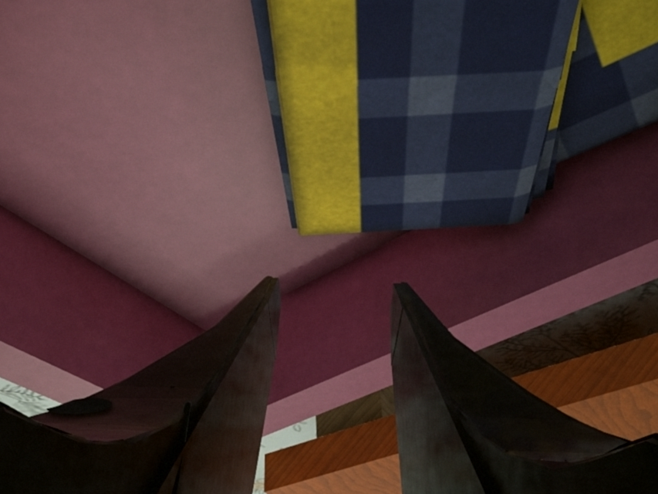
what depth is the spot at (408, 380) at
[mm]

I'd estimate 119mm.

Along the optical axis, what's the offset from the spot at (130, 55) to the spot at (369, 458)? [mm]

It's 90mm farther away.

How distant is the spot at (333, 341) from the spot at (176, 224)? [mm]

Just about 84mm.

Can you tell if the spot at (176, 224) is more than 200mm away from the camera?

yep

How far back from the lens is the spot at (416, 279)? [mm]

Roughly 273mm from the viewpoint.

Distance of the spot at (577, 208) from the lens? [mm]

I'd say 243mm.

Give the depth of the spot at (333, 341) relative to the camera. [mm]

Close to 283mm.

